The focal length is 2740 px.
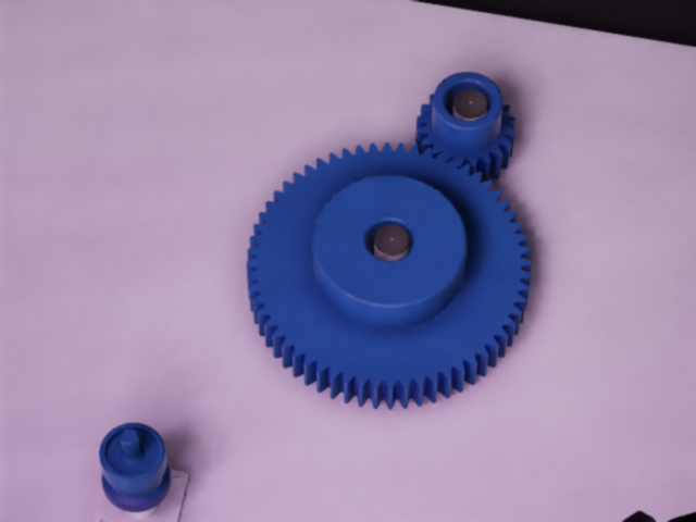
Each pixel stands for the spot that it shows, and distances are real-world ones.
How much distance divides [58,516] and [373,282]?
0.275 feet

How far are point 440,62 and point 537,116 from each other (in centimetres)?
2.7

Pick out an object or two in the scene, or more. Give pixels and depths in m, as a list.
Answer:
- large blue gear (314,320): 0.595 m
- small blue stepped cylinder (146,473): 0.558 m

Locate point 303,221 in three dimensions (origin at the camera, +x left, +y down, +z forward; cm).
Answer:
(1.0, -0.9, 60.7)

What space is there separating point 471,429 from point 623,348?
0.039 metres

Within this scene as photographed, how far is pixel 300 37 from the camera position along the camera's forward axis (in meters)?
0.644

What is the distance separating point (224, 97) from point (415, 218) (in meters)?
0.065

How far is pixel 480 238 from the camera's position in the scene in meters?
0.605

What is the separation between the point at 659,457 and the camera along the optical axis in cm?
59.0

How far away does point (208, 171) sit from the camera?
0.625 meters

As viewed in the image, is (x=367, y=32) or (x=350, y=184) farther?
(x=367, y=32)

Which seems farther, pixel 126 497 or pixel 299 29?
pixel 299 29

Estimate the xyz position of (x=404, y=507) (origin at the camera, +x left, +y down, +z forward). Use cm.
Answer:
(-1.2, 5.3, 58.4)

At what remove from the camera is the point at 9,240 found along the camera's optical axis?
61.6 cm

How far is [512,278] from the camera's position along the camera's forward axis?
60.0cm

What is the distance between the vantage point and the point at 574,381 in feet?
1.966

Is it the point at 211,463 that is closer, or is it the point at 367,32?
the point at 211,463

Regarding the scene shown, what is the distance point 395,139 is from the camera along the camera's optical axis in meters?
0.630
